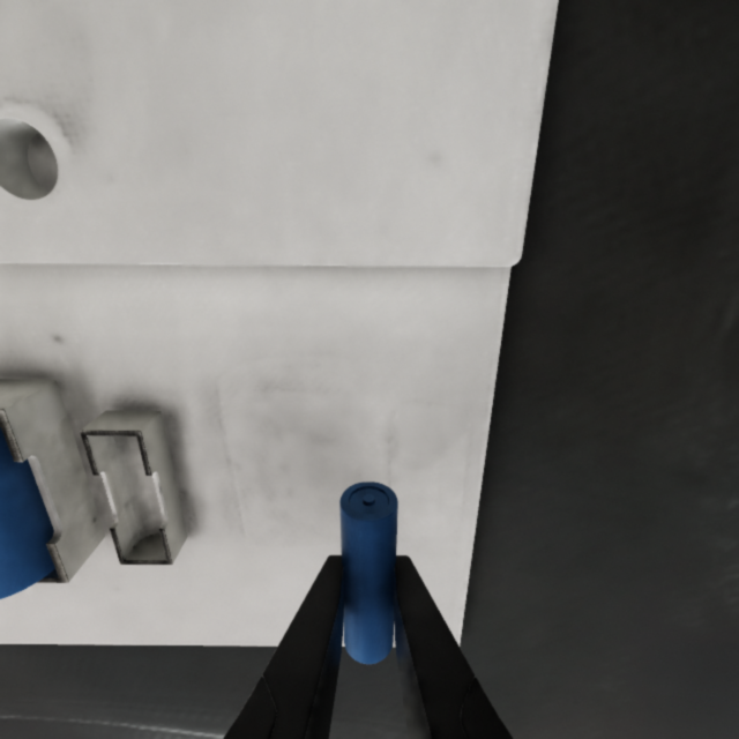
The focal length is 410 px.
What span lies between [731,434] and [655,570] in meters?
0.067

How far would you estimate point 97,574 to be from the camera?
0.537ft

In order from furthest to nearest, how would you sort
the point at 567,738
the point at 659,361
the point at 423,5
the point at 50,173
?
the point at 567,738 → the point at 659,361 → the point at 50,173 → the point at 423,5

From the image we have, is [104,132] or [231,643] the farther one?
[231,643]

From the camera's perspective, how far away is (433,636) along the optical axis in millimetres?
83

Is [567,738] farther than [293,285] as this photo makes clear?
Yes

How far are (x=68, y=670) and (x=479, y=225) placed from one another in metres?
0.267

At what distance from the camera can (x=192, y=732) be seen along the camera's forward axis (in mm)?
215

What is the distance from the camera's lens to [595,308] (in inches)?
5.04

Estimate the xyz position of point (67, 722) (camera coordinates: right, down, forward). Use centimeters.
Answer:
(-15.8, 18.4, 21.2)

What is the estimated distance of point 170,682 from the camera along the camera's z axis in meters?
0.199

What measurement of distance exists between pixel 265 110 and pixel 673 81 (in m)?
0.104

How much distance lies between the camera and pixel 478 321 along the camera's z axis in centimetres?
12.3

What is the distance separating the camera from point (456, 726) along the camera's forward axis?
67 millimetres

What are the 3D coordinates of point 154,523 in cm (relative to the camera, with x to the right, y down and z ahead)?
(-8.1, 5.8, 15.3)

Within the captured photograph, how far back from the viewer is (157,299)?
0.397 feet

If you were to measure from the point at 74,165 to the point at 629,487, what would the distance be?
20.0 cm

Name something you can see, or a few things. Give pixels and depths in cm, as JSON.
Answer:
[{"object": "thin blue cylinder", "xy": [364, 540], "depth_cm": 9.4}]
